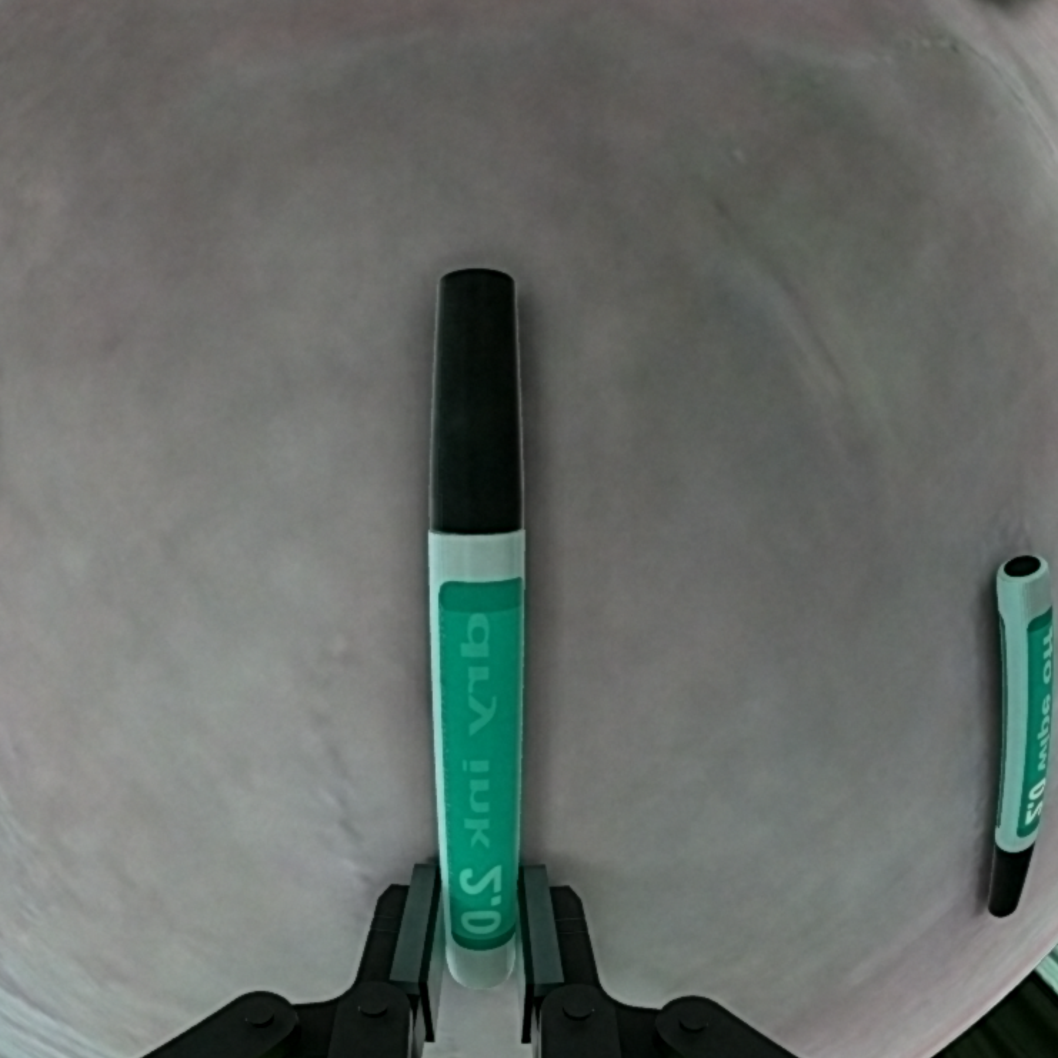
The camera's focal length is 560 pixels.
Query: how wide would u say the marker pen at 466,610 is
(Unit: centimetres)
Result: 1.6 cm
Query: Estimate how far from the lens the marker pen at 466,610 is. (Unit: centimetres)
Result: 8.9 cm
